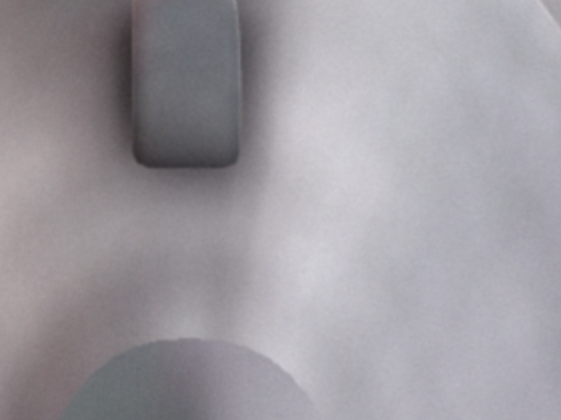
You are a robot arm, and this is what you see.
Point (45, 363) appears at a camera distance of 62 mm.
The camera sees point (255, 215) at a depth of 67 mm.
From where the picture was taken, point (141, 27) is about 69 mm away.
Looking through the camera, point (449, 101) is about 75 mm away.
